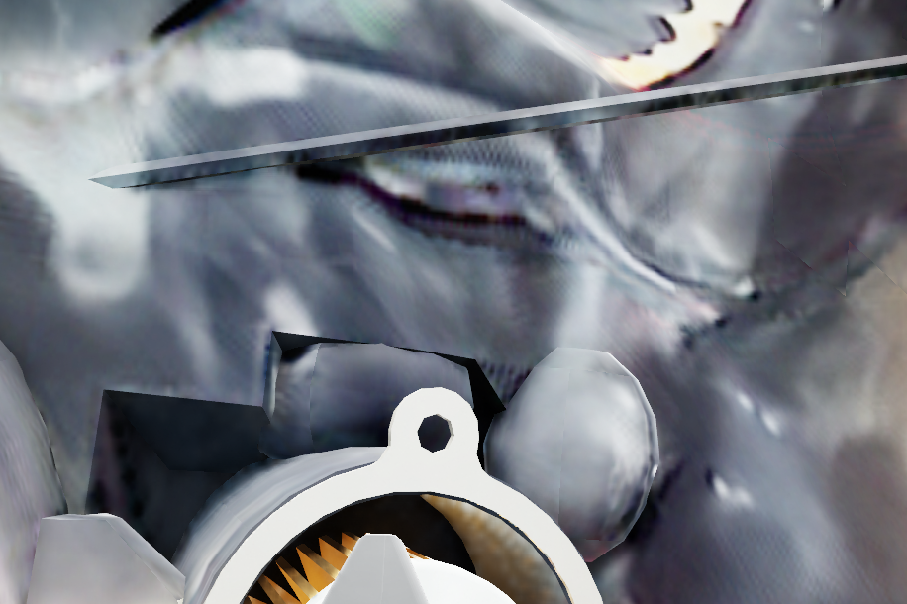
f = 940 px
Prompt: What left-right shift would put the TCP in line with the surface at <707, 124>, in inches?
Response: 2.8 in to the right.

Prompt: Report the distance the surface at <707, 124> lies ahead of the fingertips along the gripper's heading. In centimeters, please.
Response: 12.0 cm.

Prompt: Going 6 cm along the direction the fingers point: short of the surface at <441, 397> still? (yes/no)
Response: No.

